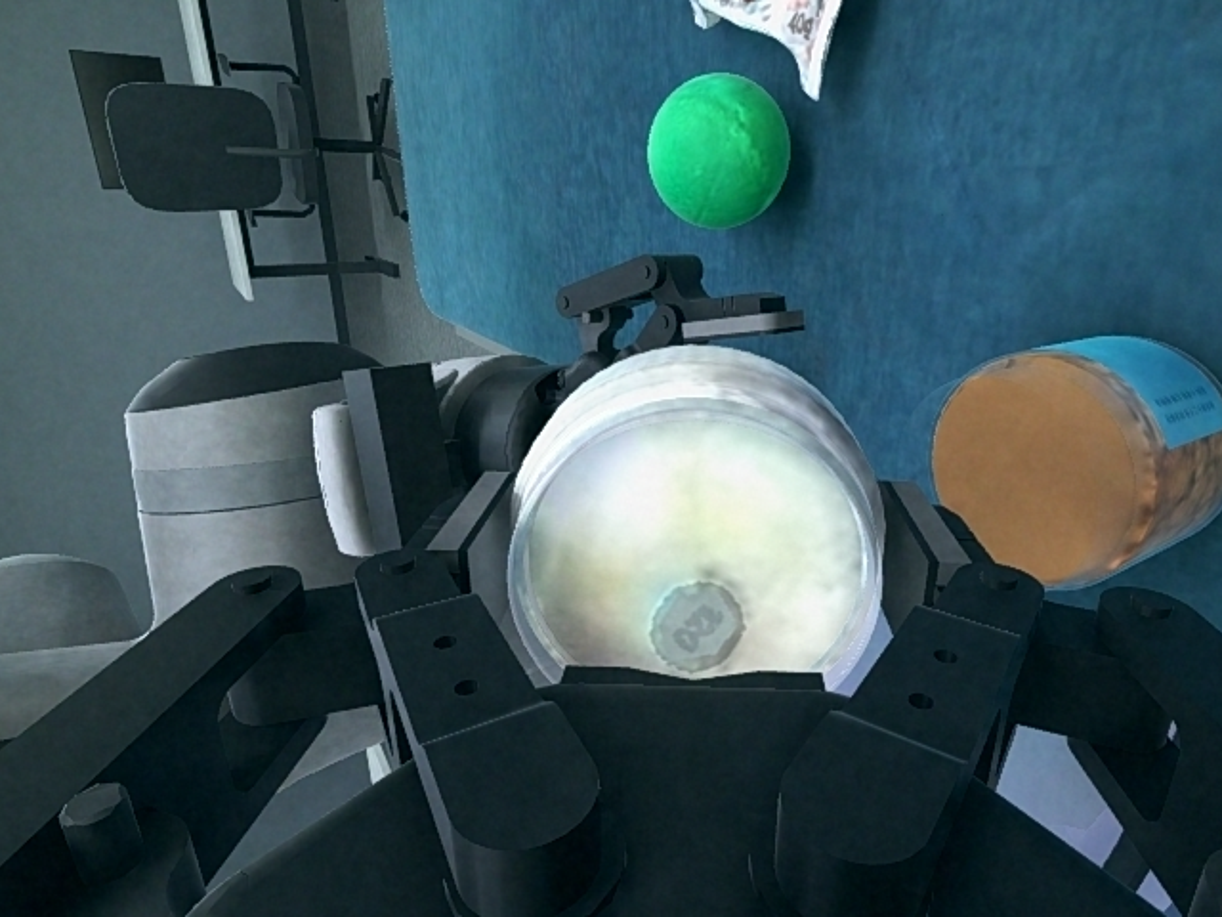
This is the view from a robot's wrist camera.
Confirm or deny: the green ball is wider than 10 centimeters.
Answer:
no
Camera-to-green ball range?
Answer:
about 30.0 centimeters
